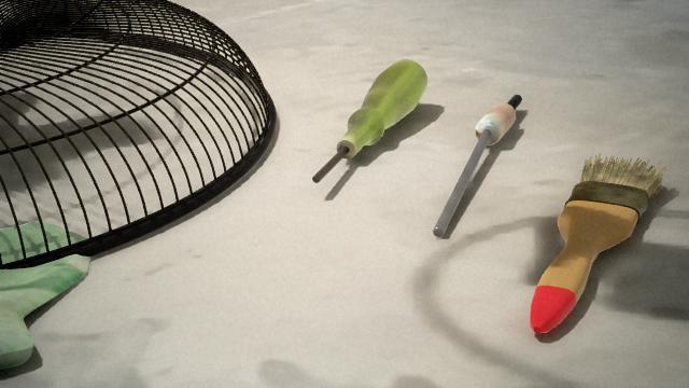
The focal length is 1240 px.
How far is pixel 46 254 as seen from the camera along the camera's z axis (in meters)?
0.613

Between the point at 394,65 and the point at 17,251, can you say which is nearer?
the point at 17,251

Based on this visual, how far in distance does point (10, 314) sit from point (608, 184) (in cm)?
32.1

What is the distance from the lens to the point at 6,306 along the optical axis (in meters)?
0.557

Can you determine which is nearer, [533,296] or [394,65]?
[533,296]

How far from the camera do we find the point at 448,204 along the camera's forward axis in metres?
0.665

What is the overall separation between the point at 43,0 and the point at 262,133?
20.2 centimetres

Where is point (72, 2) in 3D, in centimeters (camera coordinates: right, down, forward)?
(-18.7, -13.1, 85.3)

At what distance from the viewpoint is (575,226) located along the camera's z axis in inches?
24.62

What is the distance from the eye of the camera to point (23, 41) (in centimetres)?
76.0

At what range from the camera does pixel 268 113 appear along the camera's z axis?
0.811 metres

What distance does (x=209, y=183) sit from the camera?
2.287 ft

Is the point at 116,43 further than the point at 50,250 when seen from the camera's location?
Yes

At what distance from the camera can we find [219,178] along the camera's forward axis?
2.311 feet

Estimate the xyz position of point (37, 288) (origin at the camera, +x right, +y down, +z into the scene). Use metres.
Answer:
(-0.144, 0.044, 0.581)

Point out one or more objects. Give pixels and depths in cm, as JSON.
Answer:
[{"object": "yellow paint brush", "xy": [591, 218], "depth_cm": 63.5}, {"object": "green screwdriver", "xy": [403, 79], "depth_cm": 80.5}, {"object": "black fan cage", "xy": [38, 13], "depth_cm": 82.5}]

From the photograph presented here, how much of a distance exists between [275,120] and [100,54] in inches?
5.02

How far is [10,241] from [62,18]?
0.741 ft
